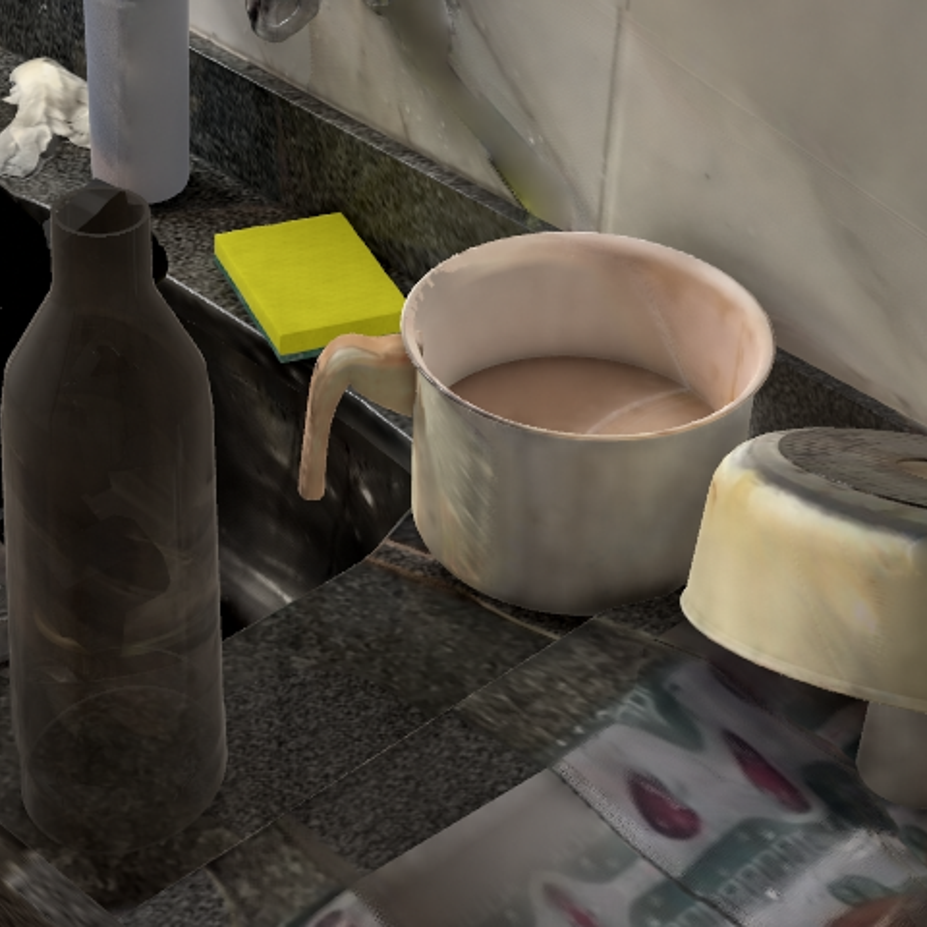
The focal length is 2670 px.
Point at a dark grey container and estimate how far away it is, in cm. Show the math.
Pixel: (76, 418)
Opposite edges: (4, 524), (216, 515)
Apparent size = √((216 − 4)² + (524 − 515)²) = 212 px
Actual size ≈ 8.1 cm
Depth = focal length × actual size ÷ apparent size = 2670 × 8.1 ÷ 212 = 102.0 cm
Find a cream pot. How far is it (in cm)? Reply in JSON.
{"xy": [549, 501], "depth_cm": 117.1}
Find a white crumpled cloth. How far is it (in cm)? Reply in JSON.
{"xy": [51, 97], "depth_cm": 156.8}
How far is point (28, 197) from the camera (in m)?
1.505
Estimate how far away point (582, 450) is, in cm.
115.2
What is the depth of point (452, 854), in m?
1.064
